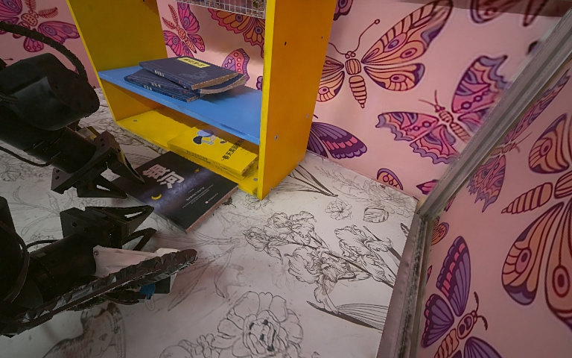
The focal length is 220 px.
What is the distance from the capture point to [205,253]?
361 millimetres

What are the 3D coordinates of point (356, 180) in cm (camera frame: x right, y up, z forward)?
(17.9, -0.5, 56.2)

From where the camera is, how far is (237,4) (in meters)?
0.402

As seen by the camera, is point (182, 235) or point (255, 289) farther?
point (182, 235)

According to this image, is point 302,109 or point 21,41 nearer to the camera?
point 302,109

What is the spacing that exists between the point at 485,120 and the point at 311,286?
44.3 cm

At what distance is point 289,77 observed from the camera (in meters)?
0.357

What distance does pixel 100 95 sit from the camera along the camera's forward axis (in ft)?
2.526

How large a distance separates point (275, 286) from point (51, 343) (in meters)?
0.265

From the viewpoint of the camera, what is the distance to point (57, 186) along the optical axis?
323 mm

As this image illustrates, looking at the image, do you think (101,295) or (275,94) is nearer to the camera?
(101,295)

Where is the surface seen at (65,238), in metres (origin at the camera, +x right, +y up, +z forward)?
(-0.254, -0.068, 0.255)

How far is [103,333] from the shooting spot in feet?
0.874

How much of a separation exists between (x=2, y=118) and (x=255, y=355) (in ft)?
1.334

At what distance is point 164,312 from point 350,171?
0.490 m

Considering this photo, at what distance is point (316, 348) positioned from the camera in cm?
27.9

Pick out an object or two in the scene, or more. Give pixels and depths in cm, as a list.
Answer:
- dark blue book [194, 74]: 47.9 cm
- yellow book [251, 169]: 51.0 cm

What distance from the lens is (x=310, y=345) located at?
28.0 cm
